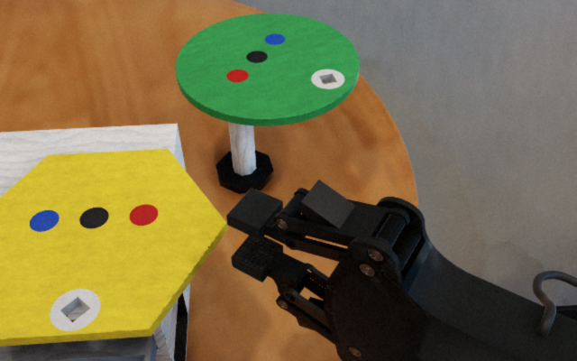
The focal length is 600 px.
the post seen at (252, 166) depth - 0.43 m
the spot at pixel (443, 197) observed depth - 0.95 m
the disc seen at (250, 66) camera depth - 0.39 m
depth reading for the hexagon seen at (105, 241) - 0.28 m
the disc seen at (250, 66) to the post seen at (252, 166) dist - 0.08 m
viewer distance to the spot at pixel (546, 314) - 0.21 m
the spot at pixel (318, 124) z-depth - 0.48 m
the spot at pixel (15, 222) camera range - 0.29 m
